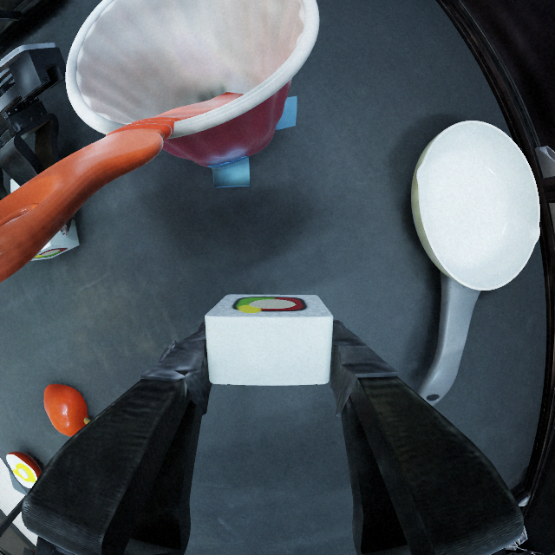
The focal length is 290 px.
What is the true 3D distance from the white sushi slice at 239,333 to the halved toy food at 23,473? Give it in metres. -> 0.389 m
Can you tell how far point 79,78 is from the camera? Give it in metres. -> 0.072 m
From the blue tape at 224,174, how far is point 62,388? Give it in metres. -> 0.233 m
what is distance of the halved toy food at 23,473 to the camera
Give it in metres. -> 0.187 m
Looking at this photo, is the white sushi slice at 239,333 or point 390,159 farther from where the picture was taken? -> point 390,159
